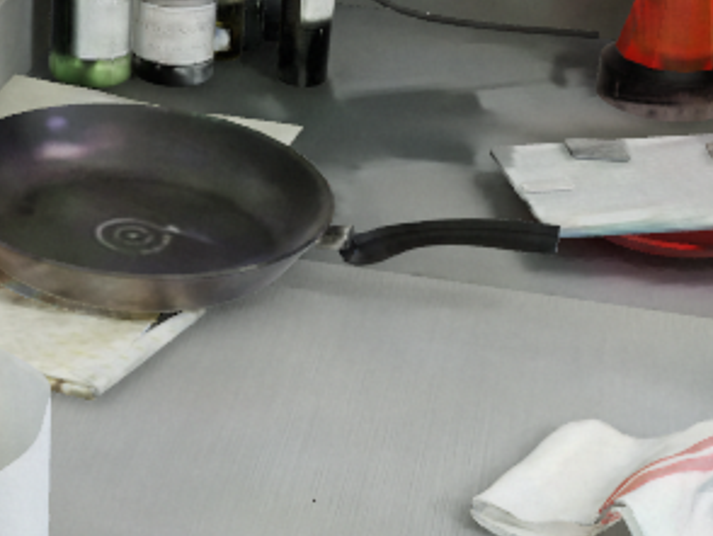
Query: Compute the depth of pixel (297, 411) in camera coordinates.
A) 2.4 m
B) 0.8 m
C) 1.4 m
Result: C
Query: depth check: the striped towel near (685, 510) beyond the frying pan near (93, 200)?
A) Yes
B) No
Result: B
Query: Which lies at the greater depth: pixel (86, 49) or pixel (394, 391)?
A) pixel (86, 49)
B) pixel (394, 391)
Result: A
